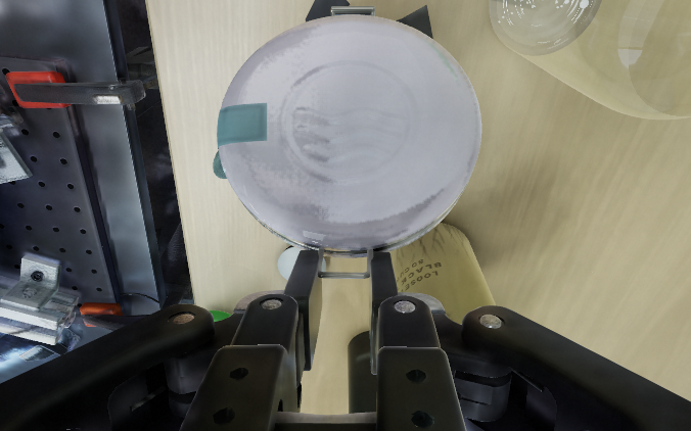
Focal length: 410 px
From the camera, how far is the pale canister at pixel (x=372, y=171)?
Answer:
Around 13.3cm.
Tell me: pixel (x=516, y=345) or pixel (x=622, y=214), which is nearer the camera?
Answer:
Pixel (x=516, y=345).
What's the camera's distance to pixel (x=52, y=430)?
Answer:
Around 6.8cm.
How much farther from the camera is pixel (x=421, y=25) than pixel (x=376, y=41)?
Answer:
Around 16.2cm.
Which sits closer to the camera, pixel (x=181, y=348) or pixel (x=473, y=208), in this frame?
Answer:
Pixel (x=181, y=348).
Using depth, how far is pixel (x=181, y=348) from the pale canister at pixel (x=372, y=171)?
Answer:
Around 7.7cm.
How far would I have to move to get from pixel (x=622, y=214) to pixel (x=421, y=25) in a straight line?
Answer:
Around 27.9cm.
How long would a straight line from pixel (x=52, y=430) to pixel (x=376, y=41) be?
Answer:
Around 14.1cm.
